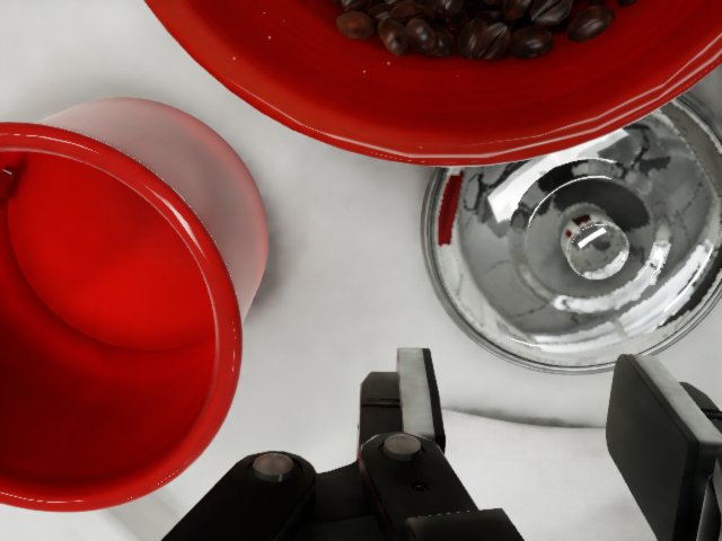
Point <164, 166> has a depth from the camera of 193 mm.
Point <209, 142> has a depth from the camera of 231 mm.
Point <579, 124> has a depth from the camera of 184 mm.
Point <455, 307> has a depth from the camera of 256 mm.
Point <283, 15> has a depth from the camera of 204 mm.
